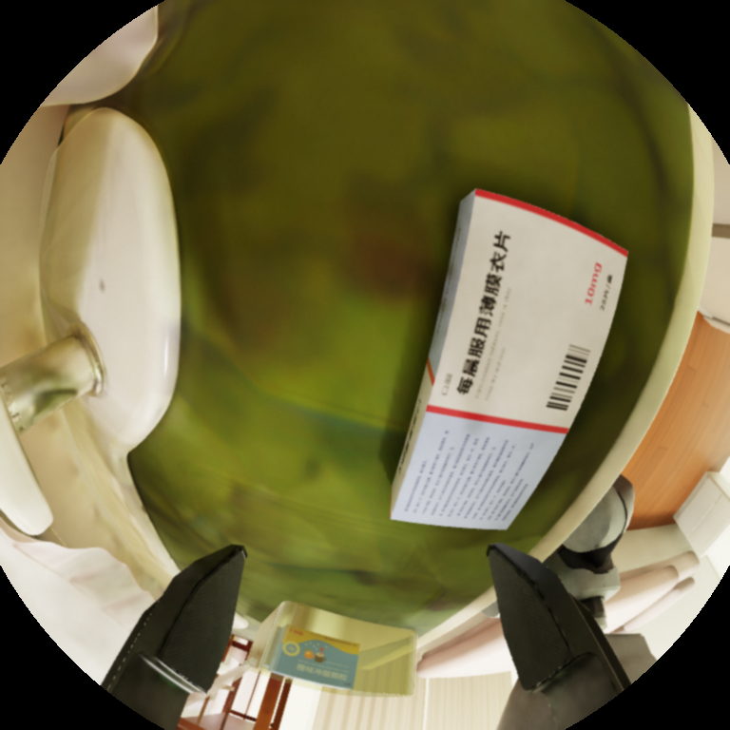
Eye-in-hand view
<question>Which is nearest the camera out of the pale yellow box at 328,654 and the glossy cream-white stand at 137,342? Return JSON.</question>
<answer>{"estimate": "glossy cream-white stand"}</answer>
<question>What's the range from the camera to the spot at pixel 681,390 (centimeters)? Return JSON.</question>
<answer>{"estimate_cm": 76.6}</answer>
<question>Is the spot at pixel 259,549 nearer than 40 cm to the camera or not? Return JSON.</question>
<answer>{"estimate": true}</answer>
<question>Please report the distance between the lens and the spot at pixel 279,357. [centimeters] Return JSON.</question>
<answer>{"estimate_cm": 12.2}</answer>
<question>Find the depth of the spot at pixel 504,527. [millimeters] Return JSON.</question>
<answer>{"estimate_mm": 115}</answer>
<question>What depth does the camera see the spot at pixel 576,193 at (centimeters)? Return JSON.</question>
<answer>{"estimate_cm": 7.8}</answer>
